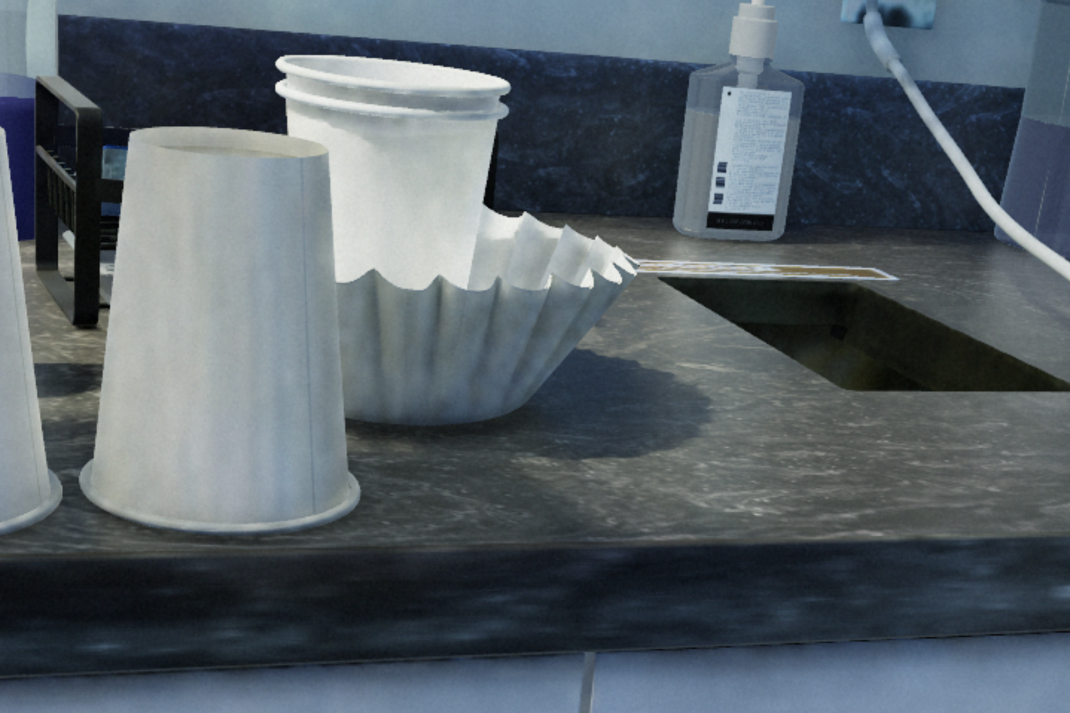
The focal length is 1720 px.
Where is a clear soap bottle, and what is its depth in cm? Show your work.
Location: (728, 113)
Edges: (686, 113), (799, 127)
Span in pixels = sqrt((799 - 686)^2 + (127 - 113)^2) = 114 px
True span ≈ 7.3 cm
Distance from the camera = focal length * true span / span in pixels = 1720 * 7.3 / 114 = 110.1 cm
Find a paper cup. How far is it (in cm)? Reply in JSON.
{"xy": [182, 325], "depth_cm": 50.0}
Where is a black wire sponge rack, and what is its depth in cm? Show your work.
Location: (54, 177)
Edges: (87, 98), (87, 325)
Span in pixels = 325 - 98 = 227 px
True span ≈ 9.3 cm
Distance from the camera = focal length * true span / span in pixels = 1720 * 9.3 / 227 = 70.5 cm
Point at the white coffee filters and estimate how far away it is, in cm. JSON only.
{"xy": [433, 383], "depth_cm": 61.6}
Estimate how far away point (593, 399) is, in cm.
70.2
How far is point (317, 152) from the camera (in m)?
0.53
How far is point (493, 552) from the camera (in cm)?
53.0
